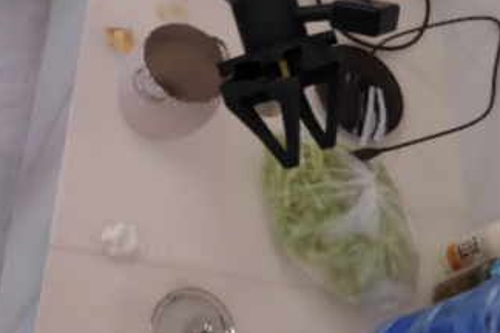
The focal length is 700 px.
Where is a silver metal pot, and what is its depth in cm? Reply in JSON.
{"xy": [170, 54], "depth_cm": 88.3}
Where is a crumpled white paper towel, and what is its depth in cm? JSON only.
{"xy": [127, 236], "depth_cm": 76.3}
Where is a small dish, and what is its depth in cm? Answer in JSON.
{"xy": [178, 322], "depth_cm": 77.4}
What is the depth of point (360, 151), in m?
0.936
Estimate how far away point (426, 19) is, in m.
1.212
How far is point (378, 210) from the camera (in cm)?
88.7
